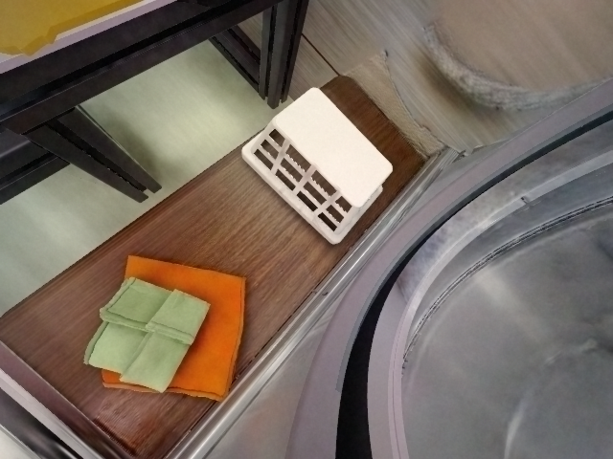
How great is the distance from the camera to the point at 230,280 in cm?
20.7

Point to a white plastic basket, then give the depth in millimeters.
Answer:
(360,179), 194 millimeters

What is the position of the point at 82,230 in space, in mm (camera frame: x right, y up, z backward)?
(-308, -2, -296)

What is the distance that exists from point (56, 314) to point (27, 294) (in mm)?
176

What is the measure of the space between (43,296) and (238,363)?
0.169 meters

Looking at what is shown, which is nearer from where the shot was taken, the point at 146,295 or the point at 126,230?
the point at 146,295

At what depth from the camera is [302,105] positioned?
0.627ft

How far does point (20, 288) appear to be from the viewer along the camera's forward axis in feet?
0.885

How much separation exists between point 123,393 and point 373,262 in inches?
9.03

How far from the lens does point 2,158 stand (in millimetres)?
156

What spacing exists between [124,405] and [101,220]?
9.72 inches

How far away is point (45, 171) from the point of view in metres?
0.184

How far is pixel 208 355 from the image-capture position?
189mm

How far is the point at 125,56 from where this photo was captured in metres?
0.166

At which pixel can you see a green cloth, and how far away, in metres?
[133,338], 0.173 metres

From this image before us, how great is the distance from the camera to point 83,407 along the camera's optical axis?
0.170m

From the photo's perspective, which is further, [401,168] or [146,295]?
[401,168]

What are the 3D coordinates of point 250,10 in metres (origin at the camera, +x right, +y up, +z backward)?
(-0.055, 0.215, -0.211)

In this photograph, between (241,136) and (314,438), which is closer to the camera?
(314,438)
